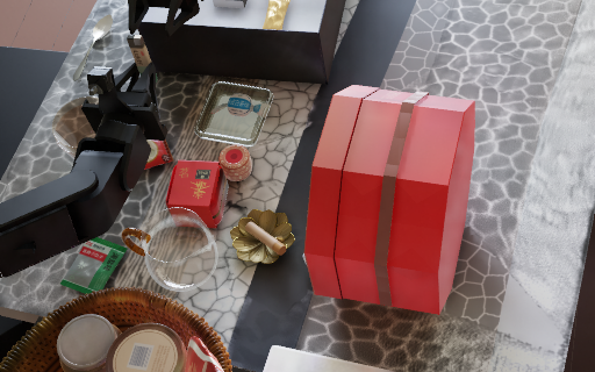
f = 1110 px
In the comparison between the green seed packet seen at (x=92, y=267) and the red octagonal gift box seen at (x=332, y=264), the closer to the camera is the red octagonal gift box.
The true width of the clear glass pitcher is 0.3 feet.
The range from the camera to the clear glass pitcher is 4.8 feet.
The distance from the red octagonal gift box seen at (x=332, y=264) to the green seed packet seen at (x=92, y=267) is 1.3 feet.
